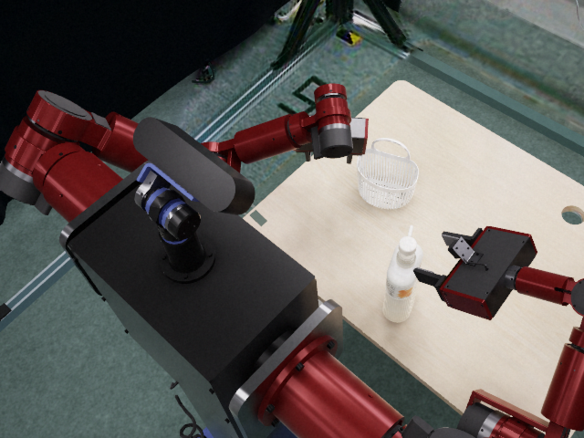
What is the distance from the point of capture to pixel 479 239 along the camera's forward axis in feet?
3.665

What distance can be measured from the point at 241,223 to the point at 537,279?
453mm

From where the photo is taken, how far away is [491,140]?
1613mm

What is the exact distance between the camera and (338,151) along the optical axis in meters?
1.154

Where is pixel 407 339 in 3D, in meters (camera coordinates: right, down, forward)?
(0.233, 0.244, 1.358)

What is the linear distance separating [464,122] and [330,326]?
0.941 metres

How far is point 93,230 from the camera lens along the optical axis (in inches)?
35.44

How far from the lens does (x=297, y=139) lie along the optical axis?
1191 millimetres

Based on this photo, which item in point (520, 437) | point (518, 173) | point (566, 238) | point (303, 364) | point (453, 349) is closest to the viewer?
point (303, 364)

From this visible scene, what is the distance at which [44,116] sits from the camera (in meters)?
1.066

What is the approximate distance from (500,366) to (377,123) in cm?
65.8

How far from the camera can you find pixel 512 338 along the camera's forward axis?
134.4cm

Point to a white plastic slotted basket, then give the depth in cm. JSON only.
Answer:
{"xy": [396, 192], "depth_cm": 144.8}

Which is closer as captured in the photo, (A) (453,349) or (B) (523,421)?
(B) (523,421)

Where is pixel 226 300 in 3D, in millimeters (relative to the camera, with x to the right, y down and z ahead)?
(-80, 101, 830)

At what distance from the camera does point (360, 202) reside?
5.065 feet

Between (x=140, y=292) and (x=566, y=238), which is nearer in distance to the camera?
(x=140, y=292)

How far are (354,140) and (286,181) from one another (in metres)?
0.309
